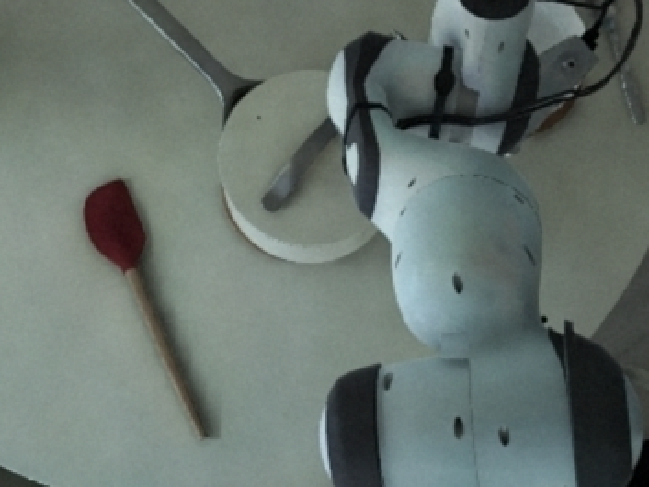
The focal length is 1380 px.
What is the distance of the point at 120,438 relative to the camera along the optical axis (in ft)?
5.126

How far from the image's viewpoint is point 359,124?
112.5 cm

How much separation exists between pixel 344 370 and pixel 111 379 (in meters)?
0.268

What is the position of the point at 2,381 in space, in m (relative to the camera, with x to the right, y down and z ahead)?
(-0.369, 0.158, 1.575)

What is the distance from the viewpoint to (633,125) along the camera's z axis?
5.449 ft

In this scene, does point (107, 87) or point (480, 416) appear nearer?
point (480, 416)

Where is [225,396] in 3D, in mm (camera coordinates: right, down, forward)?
(-113, 174, 1576)

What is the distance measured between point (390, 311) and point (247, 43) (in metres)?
0.371

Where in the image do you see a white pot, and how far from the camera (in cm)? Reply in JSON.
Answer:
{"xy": [227, 85], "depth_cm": 154.6}

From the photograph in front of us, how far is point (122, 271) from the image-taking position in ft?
5.228

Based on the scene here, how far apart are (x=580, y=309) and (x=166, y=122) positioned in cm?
53.4

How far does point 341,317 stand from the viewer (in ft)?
5.249

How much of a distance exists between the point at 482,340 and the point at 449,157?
16.6cm

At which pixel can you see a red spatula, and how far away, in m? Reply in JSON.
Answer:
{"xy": [116, 214], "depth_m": 1.612}

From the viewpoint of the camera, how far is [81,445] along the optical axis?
1560 mm

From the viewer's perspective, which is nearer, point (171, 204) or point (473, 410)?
point (473, 410)

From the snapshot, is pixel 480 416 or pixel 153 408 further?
pixel 153 408

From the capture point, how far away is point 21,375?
157.7cm

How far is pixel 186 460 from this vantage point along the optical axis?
1.558 meters
